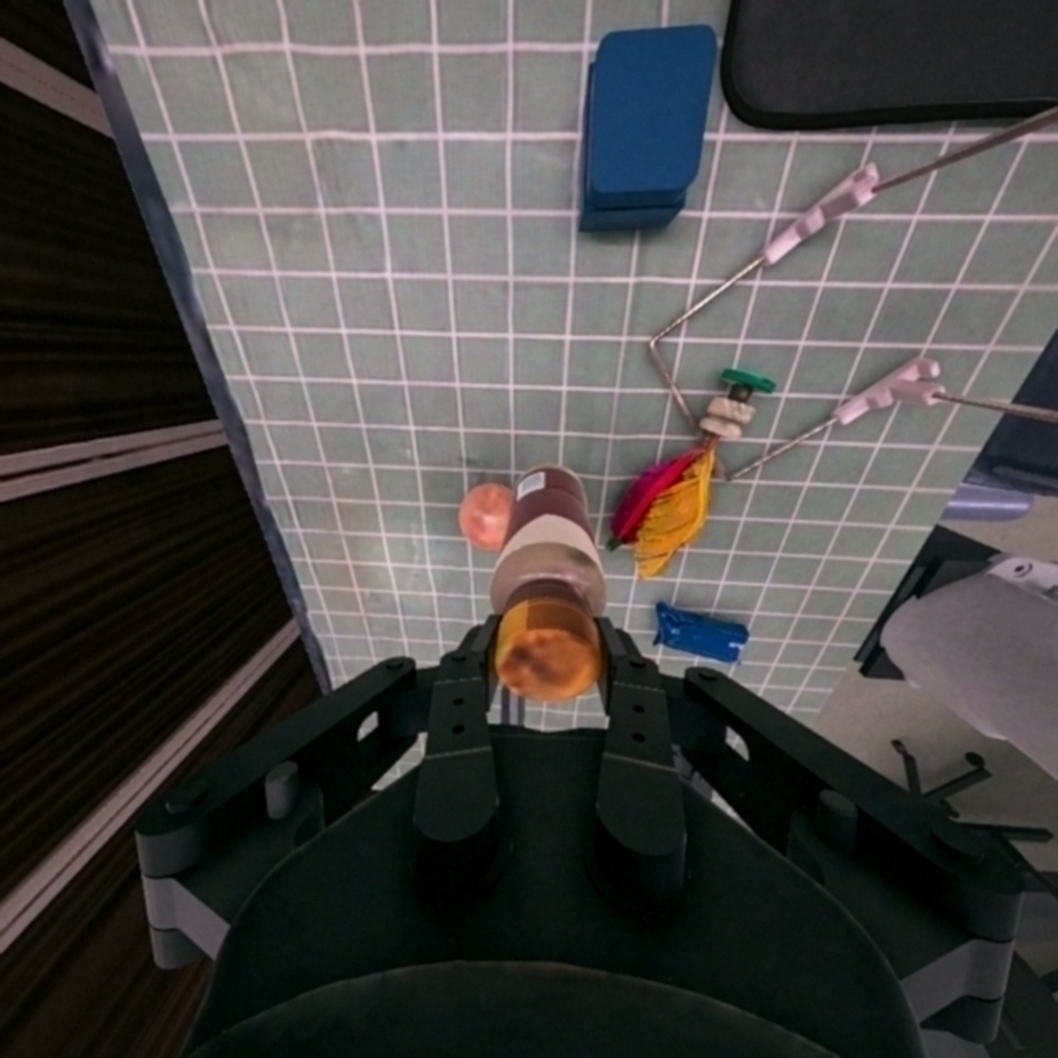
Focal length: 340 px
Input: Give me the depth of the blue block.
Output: approx. 0.176 m
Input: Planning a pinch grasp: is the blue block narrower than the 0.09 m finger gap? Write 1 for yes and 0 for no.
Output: 1
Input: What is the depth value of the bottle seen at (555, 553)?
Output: approx. 0.144 m
